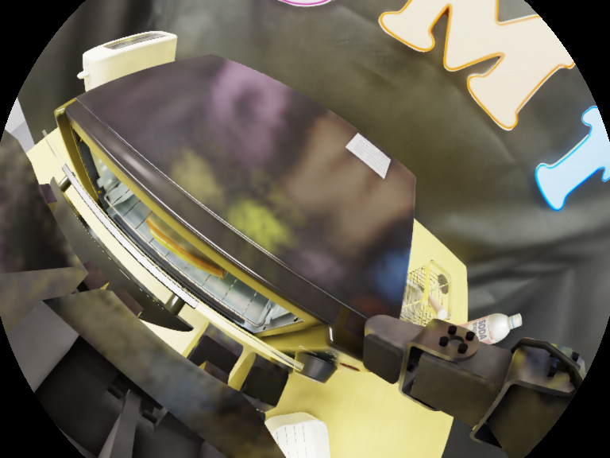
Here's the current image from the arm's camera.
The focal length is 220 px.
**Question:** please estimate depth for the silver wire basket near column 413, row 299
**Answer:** Around 40.8 centimetres

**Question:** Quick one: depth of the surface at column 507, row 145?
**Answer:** Around 32.4 centimetres

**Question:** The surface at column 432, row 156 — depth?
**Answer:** Around 46.4 centimetres

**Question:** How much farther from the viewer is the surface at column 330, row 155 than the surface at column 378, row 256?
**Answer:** Around 3.5 centimetres

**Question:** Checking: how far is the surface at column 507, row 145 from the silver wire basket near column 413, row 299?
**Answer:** Around 42.5 centimetres

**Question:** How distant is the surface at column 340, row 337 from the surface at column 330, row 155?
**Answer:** Around 14.5 centimetres

